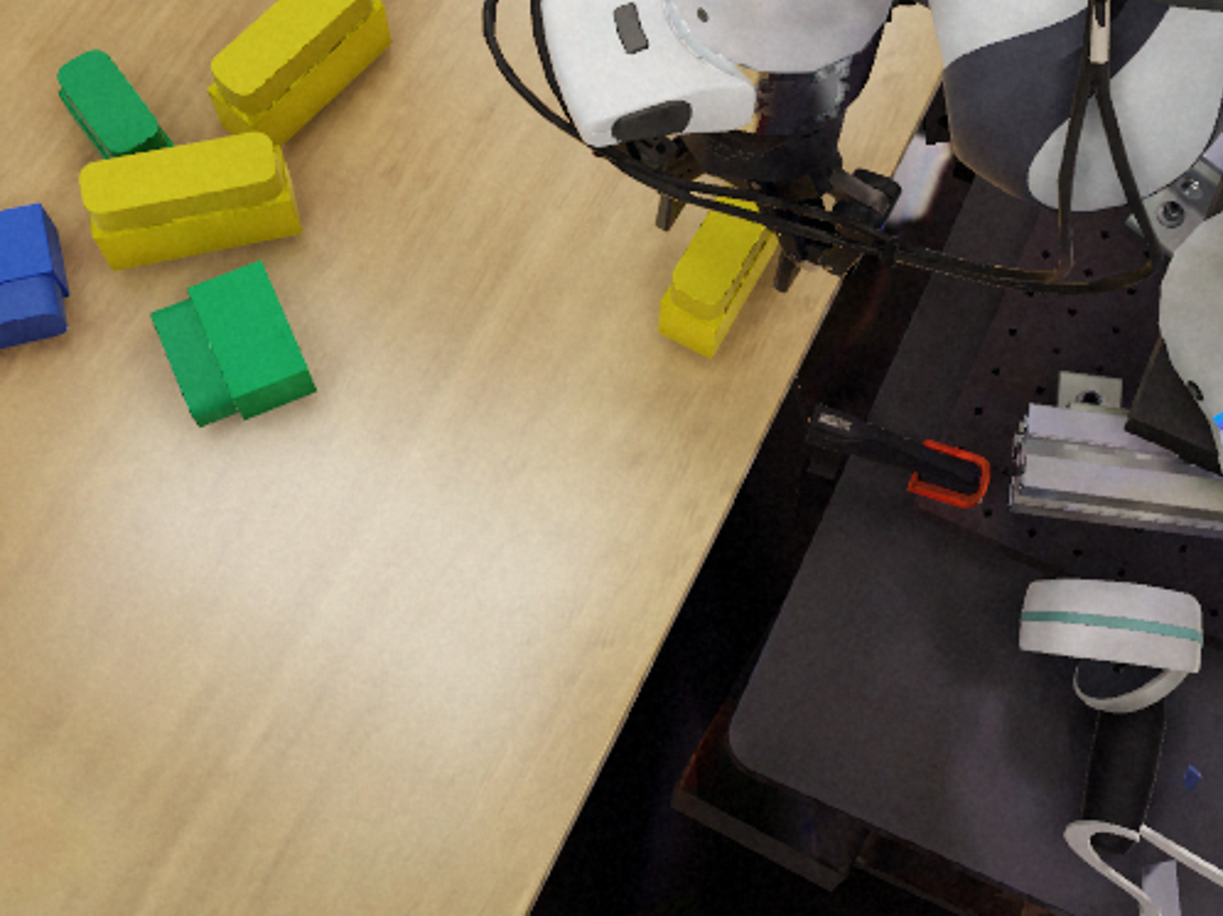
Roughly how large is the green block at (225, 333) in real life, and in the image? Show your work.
True size ~ 7.0 cm
Edge pixels: (204, 280), (258, 414)
Size in pixels = sqrt((258 - 204)**2 + (414 - 280)**2) = 144 px
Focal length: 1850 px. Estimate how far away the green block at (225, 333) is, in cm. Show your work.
Depth = focal length * true size / size in pixels = 1850 * 7.0 / 144 = 89.9 cm
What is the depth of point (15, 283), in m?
0.89
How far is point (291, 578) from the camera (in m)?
0.89
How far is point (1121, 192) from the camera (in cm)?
63.3
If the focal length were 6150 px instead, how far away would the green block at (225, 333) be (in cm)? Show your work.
Depth = focal length * true size / size in pixels = 6150 * 7.0 / 144 = 299.0 cm
